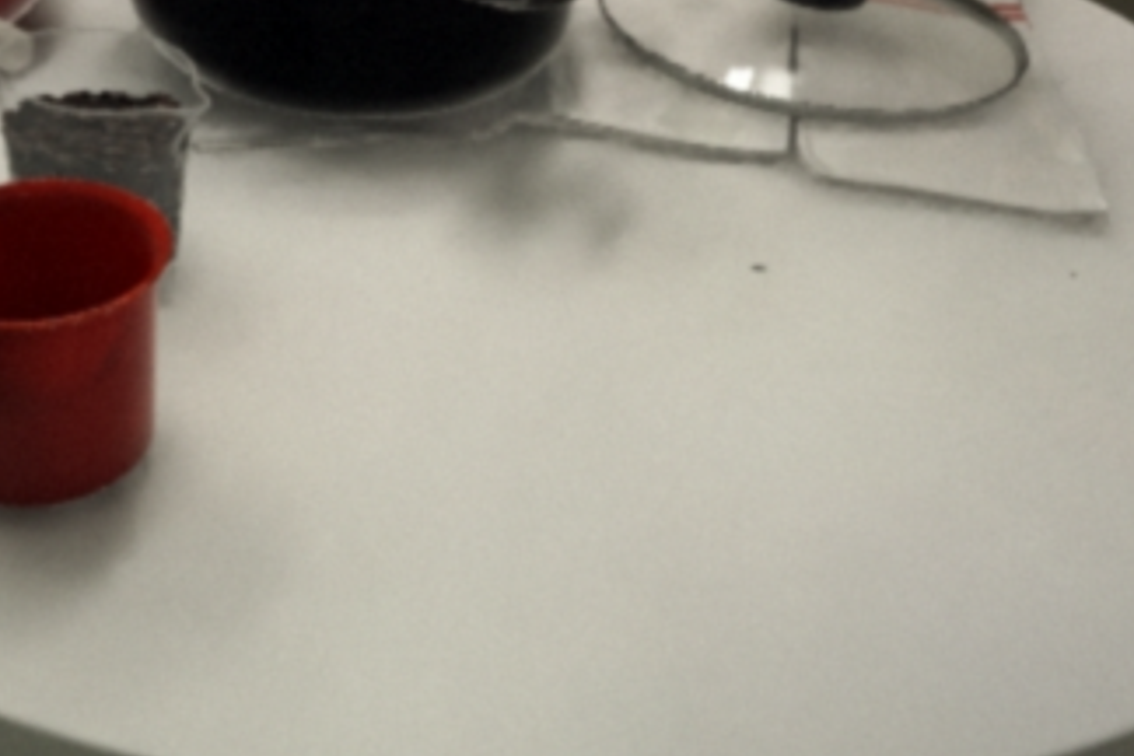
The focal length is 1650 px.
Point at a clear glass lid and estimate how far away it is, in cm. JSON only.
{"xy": [817, 8], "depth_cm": 91.7}
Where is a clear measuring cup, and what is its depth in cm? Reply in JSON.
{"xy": [68, 50], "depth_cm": 69.8}
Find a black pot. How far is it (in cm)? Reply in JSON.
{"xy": [488, 22], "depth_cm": 79.9}
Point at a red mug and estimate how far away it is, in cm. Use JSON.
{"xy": [50, 306], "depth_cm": 61.1}
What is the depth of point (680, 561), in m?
0.562
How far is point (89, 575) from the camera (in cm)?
53.3
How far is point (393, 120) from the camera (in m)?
0.823
